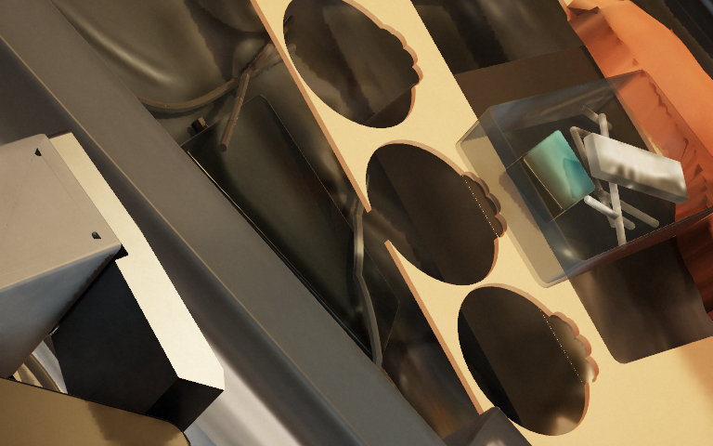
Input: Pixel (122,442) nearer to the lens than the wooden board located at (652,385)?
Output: yep
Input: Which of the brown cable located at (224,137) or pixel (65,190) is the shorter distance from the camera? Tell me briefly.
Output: Closer: pixel (65,190)
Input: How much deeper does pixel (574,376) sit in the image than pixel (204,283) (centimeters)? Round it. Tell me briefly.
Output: 18 centimetres, approximately.
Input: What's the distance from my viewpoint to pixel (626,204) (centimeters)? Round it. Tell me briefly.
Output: 101 centimetres, roughly.
